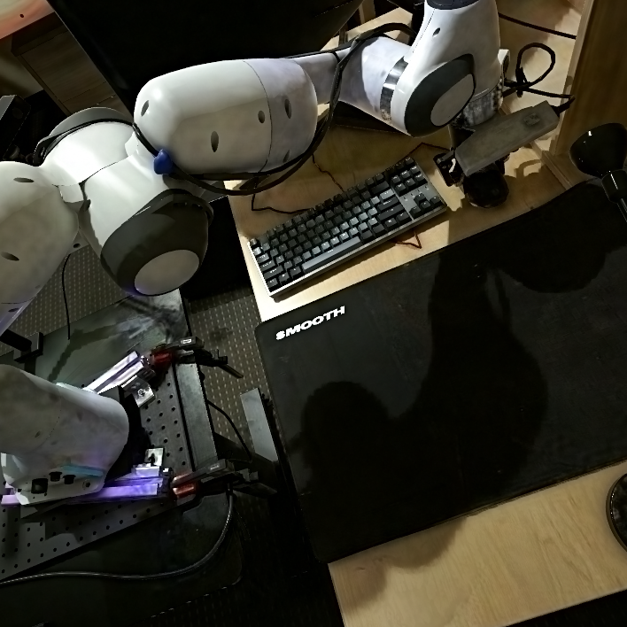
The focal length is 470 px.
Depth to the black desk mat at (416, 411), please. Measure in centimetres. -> Looking through the camera, the black desk mat at (416, 411) is about 70.5 cm away.
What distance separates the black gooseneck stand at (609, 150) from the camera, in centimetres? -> The estimated depth of the black gooseneck stand at (609, 150) from the camera is 28.6 cm.
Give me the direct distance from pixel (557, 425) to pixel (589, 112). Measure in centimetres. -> The 3D distance between pixel (557, 425) and pixel (589, 112) comes to 49.9 cm.
